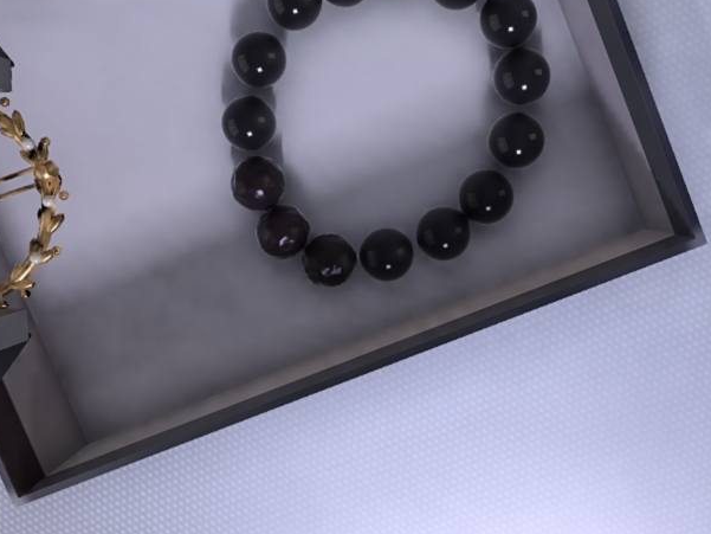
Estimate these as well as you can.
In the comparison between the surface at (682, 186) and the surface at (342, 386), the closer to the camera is the surface at (682, 186).
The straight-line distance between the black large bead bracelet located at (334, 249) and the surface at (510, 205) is 48 millimetres.
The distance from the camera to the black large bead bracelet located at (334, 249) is 208 millimetres.
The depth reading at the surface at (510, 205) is 206 millimetres.
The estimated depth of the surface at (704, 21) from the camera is 210 millimetres.
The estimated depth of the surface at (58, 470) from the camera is 209 millimetres.
